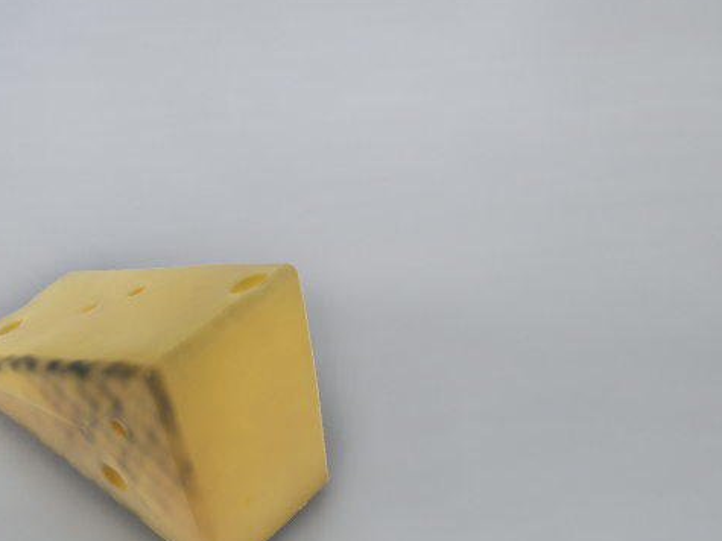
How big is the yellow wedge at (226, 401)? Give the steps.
Physical span: about 6.8 cm
Edges: (66, 273), (326, 480)
Apparent span = sqrt((326 - 66)^2 + (480 - 273)^2) = 332 px
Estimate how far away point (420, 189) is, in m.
0.232
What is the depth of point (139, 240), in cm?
21.1
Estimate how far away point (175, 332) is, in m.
0.144
